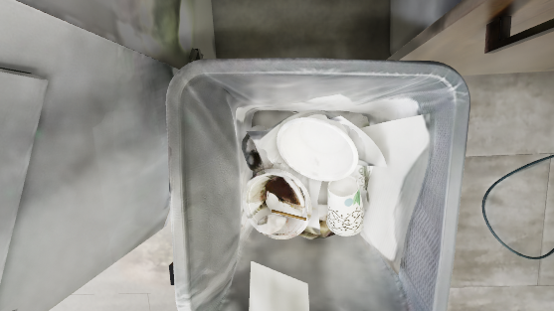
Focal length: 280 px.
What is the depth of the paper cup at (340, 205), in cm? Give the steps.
True size ≈ 7.0 cm
Opposite edges: (328, 205), (363, 205)
Apparent size = 363 - 328 = 35 px
Distance = focal length * true size / apparent size = 280 * 7.0 / 35 = 56.0 cm
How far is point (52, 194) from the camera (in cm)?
39.0
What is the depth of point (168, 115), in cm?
36.9
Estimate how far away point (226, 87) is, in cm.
42.6
